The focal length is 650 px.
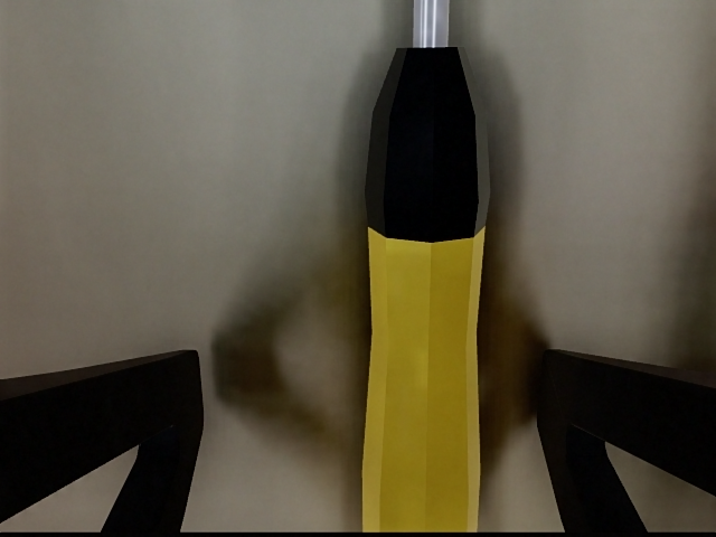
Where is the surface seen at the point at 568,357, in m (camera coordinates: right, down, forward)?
(0.030, 0.013, 0.094)

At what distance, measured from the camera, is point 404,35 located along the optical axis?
95 mm

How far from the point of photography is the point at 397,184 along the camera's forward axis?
8.6cm

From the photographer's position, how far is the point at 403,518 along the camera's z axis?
10.1 centimetres

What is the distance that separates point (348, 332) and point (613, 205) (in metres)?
0.047

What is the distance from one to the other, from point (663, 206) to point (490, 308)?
1.22 inches

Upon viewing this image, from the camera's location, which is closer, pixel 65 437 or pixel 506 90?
pixel 65 437

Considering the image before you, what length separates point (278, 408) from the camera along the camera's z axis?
0.116m

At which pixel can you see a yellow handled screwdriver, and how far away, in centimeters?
(413, 384), 9.5 centimeters

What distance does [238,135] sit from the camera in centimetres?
10.1

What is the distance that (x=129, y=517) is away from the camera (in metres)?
0.087

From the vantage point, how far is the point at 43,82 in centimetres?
10.0

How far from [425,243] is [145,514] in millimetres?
52

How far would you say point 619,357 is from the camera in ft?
0.359

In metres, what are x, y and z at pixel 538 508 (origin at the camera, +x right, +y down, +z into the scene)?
(0.033, 0.044, 0.120)

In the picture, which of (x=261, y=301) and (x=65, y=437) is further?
(x=261, y=301)

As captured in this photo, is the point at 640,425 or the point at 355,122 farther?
the point at 355,122

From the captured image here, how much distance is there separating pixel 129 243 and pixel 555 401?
0.240ft
